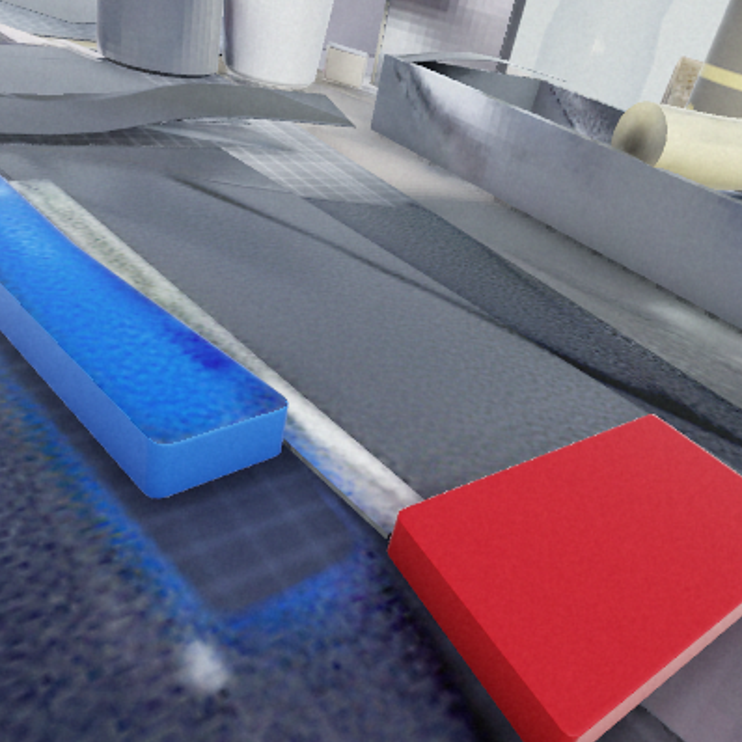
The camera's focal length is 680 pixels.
Planning a pinch grasp on the red rectangular block: how wide is it in centimeters? Roughly is fine.
5 centimetres
Give me the range from the camera to the red rectangular block. Measure in centimeters. Roughly is fine.
13 centimetres
